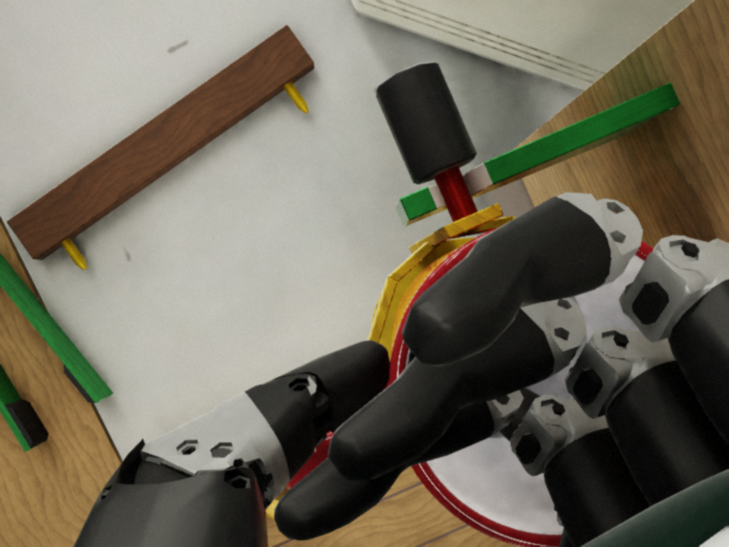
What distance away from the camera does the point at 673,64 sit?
0.177 meters

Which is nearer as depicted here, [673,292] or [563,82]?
[673,292]

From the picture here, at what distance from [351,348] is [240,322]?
0.287m

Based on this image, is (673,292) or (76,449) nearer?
(673,292)

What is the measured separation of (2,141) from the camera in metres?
0.438

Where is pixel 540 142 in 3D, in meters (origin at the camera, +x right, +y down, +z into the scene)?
(0.043, -0.032, 0.181)

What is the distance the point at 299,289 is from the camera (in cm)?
44.0

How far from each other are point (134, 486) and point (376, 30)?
370mm

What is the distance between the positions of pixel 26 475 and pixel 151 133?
0.216 metres

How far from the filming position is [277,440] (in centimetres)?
13.8

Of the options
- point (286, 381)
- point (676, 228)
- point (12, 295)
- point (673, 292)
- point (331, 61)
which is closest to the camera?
point (673, 292)

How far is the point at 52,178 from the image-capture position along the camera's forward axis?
1.439 feet

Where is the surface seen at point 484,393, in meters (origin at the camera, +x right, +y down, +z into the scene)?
(0.017, 0.017, 0.106)

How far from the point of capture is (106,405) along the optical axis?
0.438 meters

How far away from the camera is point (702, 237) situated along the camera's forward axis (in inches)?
7.81

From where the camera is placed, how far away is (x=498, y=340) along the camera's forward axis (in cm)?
10.7
